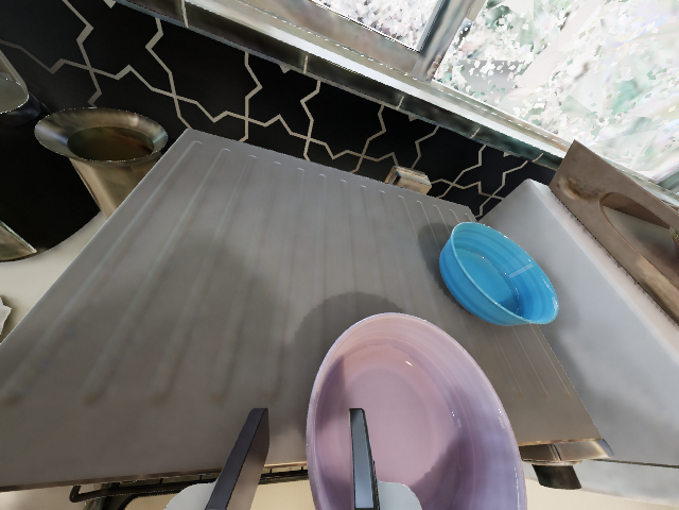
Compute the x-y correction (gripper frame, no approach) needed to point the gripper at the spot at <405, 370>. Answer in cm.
6.2 cm right / 1.7 cm down.
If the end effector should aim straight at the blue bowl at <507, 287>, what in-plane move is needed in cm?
20.7 cm right / 1.6 cm up.
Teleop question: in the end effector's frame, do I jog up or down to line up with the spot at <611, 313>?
Down.
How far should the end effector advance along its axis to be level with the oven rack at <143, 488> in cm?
About 4.8 cm.
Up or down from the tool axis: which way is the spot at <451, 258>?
Up.
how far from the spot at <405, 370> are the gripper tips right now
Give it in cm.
About 8.8 cm.
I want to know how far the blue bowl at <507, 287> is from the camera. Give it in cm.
About 25.5 cm.
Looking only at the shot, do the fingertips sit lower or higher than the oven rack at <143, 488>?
Higher.
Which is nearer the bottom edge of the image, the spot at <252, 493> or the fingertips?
The spot at <252, 493>.
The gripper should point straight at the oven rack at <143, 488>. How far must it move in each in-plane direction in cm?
12.8 cm left / 10.0 cm down.
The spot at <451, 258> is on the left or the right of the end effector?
Right.
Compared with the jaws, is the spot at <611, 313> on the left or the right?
Right.
